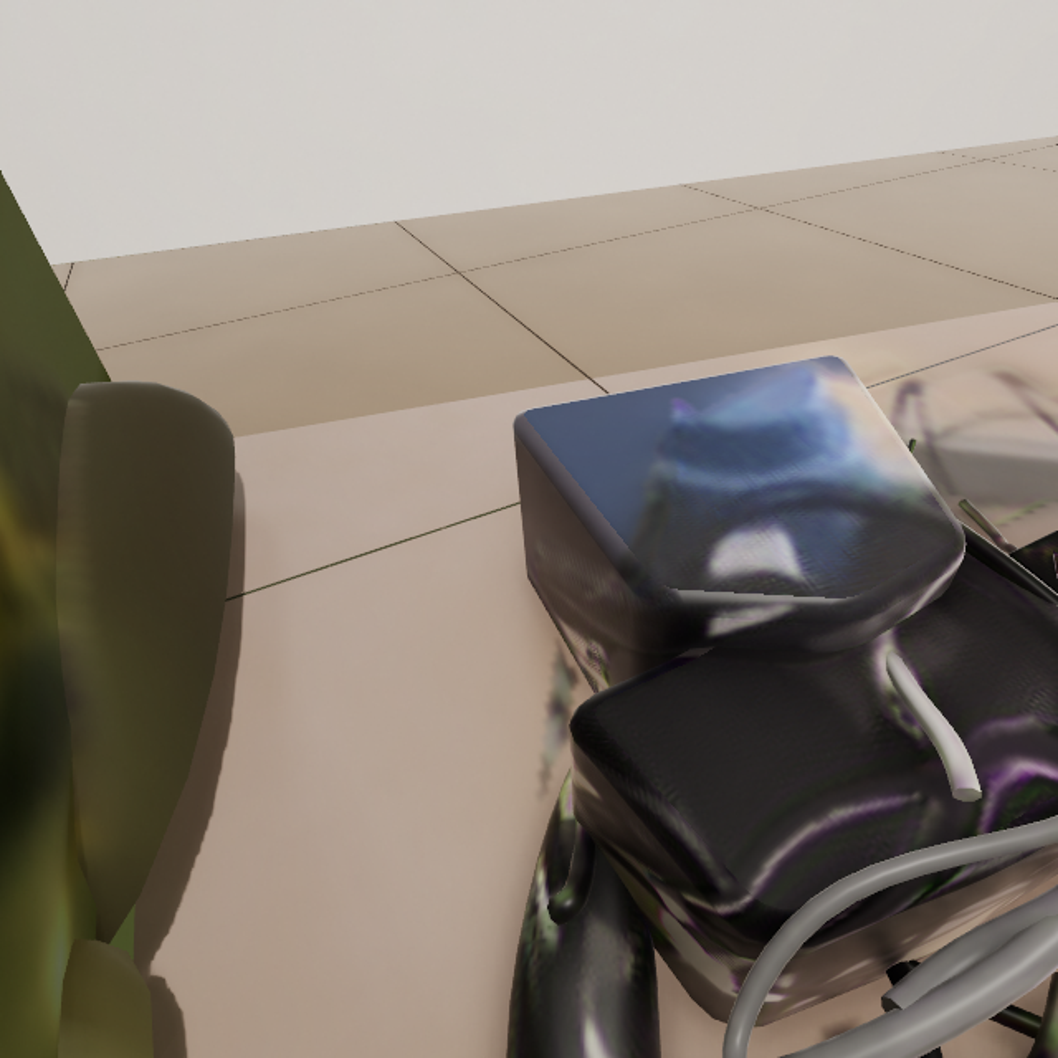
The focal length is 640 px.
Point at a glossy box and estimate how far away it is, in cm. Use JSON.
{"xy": [752, 516], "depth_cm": 20.5}
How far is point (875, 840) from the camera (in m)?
0.145
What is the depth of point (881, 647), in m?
0.184
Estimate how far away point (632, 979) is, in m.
0.174
